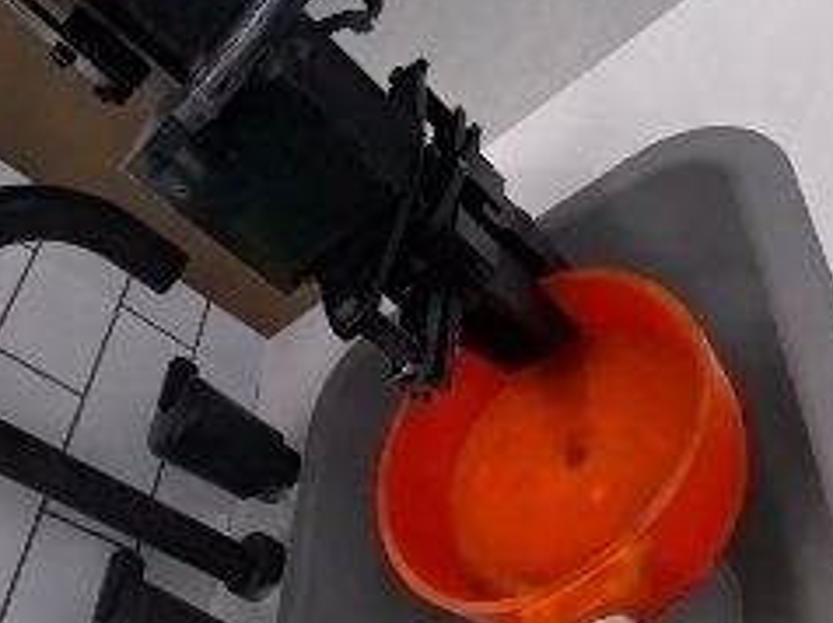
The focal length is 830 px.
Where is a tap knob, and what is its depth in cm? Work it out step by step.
Location: (197, 435)
Opposite edges: (157, 396), (269, 485)
Size in pixels = √((269 - 157)² + (485 - 396)²) = 143 px
Physical size ≈ 5.0 cm
Distance from the camera = focal length × physical size / size in pixels = 830 × 5.0 / 143 = 29.0 cm
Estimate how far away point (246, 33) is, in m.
0.16
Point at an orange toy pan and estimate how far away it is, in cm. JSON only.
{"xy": [649, 467], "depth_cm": 19.1}
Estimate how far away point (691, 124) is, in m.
0.24
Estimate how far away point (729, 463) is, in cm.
16.9
